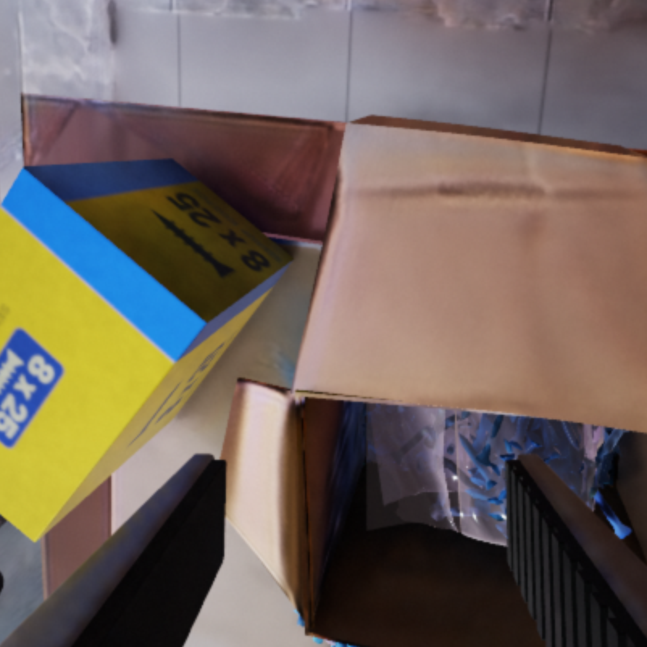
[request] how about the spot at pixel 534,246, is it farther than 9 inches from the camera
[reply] No.
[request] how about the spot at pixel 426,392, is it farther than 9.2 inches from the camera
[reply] No.
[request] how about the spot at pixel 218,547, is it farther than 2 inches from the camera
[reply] Yes.
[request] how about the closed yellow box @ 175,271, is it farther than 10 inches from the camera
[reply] No.
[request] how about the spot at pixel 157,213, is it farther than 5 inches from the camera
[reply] Yes.
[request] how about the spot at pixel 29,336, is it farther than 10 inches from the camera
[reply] No.
